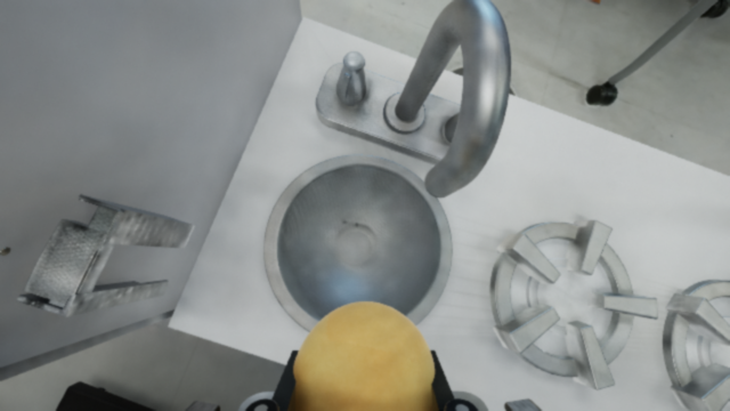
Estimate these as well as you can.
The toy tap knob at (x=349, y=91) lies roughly 7.7 inches from the fingertips.
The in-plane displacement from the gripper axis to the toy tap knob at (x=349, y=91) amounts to 0.5 inches left and 6.4 inches up.
